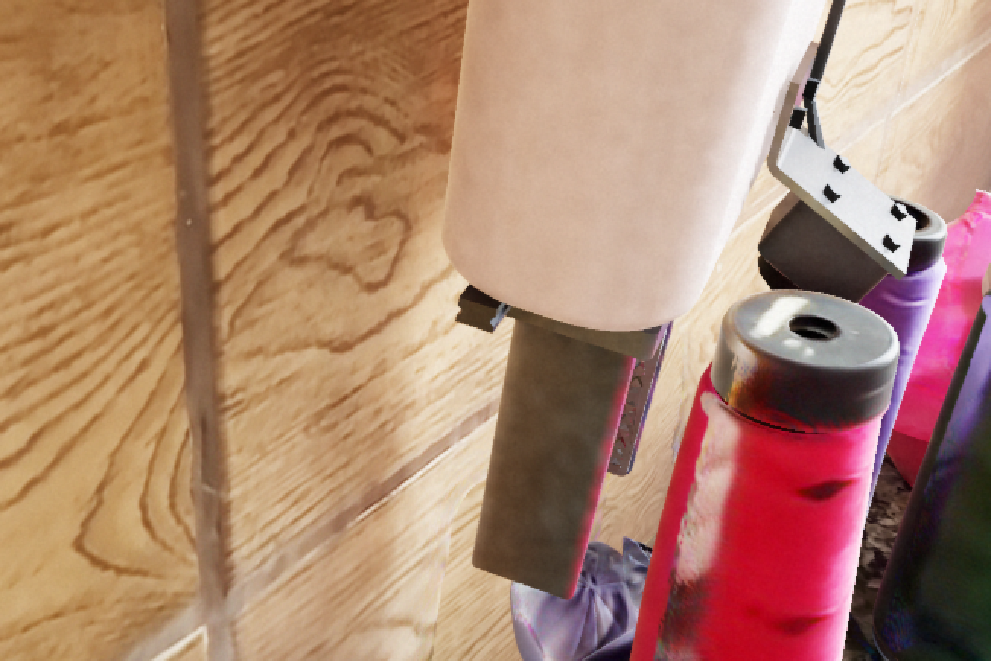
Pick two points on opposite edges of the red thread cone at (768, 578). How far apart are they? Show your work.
Actual span ≈ 4.3 cm
Opposite edges: (650, 557), (852, 594)
Apparent span = sqrt((852 - 650)^2 + (594 - 557)^2) = 205 px
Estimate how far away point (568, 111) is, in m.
0.20
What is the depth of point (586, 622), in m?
0.34
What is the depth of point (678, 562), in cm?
27.3
